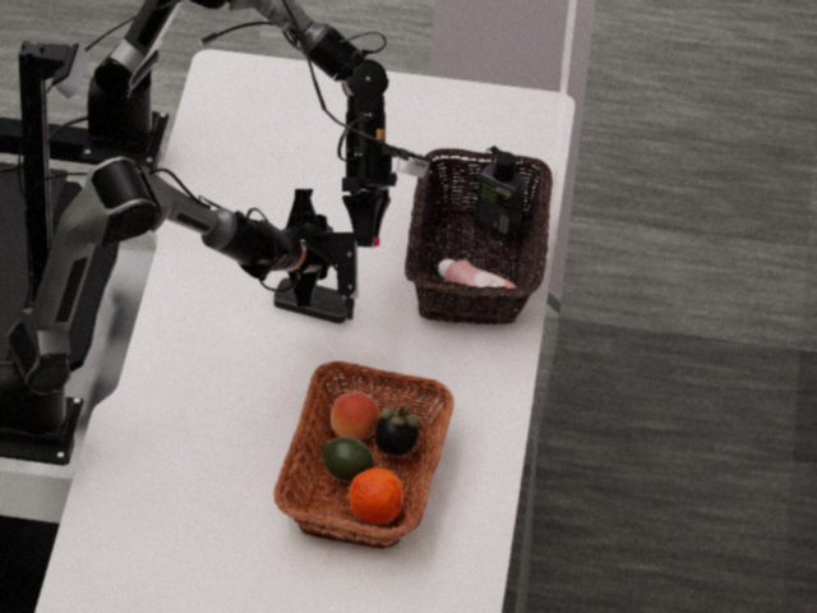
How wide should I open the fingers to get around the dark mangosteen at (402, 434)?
6 cm
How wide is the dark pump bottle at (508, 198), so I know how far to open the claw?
7 cm
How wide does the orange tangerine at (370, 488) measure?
7 cm
